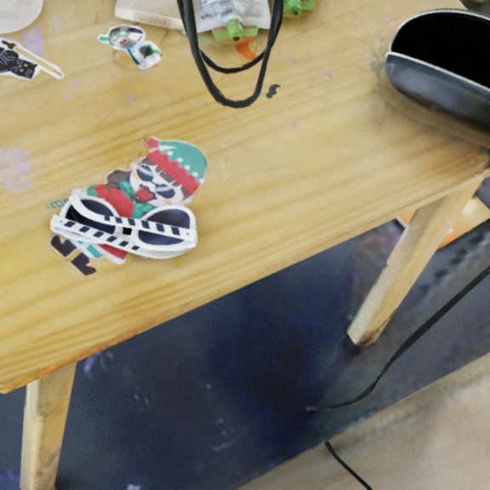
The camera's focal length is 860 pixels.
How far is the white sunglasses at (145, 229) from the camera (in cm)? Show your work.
Physical size ≈ 12.3 cm
Edges: (51, 219), (197, 235)
Size in the image = sqrt((197 - 51)^2 + (235 - 219)^2) = 147 px
Distance = focal length * physical size / size in the image = 860 * 12.3 / 147 = 72.0 cm
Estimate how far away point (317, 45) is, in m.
0.86
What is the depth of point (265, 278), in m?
1.34
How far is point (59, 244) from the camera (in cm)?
71.8
